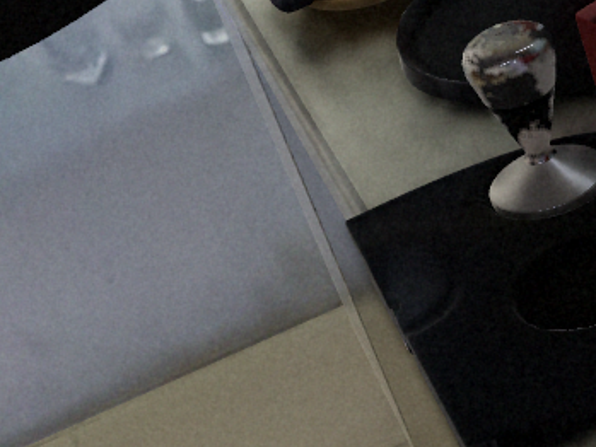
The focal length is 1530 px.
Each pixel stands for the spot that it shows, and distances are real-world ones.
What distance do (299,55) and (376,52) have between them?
6.1cm

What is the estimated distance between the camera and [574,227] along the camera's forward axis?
701mm

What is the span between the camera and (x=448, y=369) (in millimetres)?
647

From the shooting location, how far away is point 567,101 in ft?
2.701

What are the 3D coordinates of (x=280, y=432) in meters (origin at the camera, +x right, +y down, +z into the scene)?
(-0.023, 0.279, 2.034)

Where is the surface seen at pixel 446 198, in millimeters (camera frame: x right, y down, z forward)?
(74, -12, 763)

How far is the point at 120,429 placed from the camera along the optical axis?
2176 mm

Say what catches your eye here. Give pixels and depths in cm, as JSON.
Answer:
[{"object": "silver coffee tamper", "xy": [579, 174], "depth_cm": 72.7}]

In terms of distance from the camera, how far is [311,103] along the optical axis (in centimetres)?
93.3

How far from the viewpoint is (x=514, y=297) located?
678mm

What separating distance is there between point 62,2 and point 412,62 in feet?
2.206

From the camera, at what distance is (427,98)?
884mm

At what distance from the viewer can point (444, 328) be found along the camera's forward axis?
2.205 feet
